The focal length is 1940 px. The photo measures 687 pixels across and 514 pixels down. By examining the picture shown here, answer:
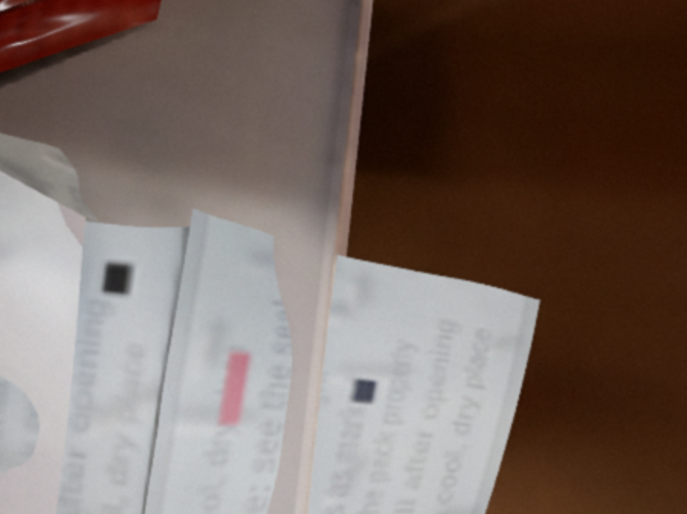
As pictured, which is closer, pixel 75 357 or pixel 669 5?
pixel 75 357

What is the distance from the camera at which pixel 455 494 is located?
13.99 inches

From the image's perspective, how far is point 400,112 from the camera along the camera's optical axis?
547 mm

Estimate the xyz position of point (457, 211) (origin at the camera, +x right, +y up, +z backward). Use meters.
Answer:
(0.031, 0.012, -0.529)

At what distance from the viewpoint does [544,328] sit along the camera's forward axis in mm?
509

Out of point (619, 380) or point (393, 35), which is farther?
point (393, 35)

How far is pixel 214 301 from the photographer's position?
13.89 inches

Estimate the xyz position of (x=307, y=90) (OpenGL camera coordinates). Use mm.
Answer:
(-7, 33, -384)

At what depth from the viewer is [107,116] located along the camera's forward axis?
0.382 meters

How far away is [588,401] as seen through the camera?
49.7 cm

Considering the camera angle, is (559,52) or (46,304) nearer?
(46,304)

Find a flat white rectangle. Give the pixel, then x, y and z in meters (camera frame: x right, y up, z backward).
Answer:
(393, 356), at (0.009, -0.019, -0.362)

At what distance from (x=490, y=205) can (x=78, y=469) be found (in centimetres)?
22.6

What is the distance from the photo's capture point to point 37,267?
339 millimetres

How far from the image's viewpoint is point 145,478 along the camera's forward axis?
0.333 metres

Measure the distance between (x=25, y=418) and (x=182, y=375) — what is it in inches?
1.21

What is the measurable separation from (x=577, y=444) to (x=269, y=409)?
0.165 metres

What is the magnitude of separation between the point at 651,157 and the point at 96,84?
0.201 meters
